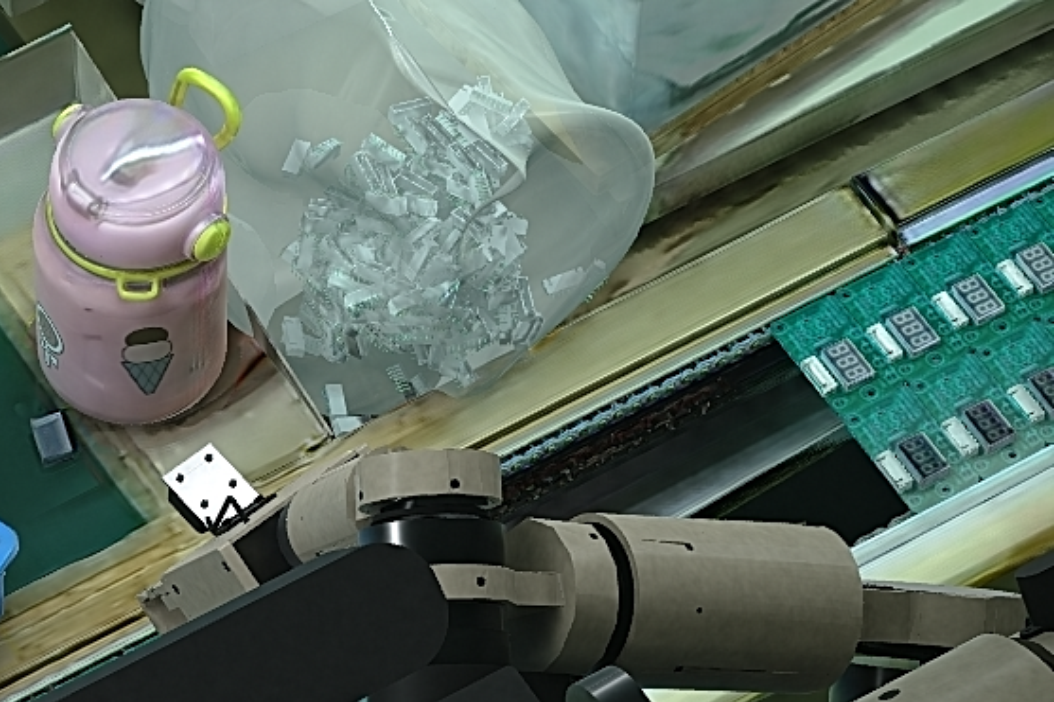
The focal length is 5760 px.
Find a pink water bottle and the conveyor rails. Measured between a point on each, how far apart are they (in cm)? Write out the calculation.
Pink water bottle: pixel (84, 332), depth: about 263.3 cm
Conveyor rails: pixel (527, 419), depth: about 269.4 cm
Gap across the image: about 21.1 cm
Depth gap = 269.4 - 263.3 = 6.1 cm
Total distance = sqrt(gap across the image^2 + depth gap^2) = sqrt(21.1^2 + 6.1^2) = 22.0 cm
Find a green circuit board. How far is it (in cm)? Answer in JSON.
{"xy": [886, 318], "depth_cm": 271.7}
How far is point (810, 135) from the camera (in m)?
2.79
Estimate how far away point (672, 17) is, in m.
2.67
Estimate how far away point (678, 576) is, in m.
2.27
